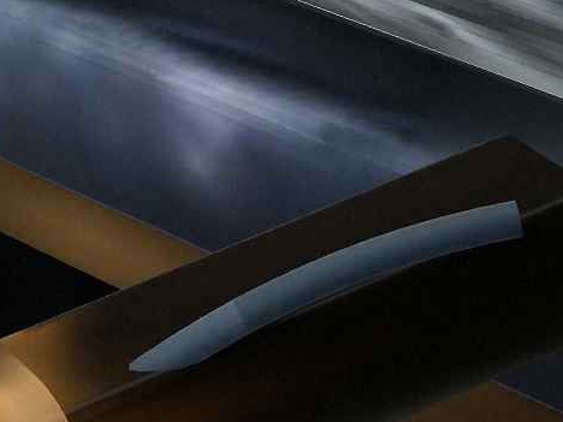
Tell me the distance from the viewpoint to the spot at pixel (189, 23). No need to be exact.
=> ~47 cm
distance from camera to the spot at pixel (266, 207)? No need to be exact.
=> ~46 cm
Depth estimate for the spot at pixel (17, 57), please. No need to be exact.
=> ~48 cm
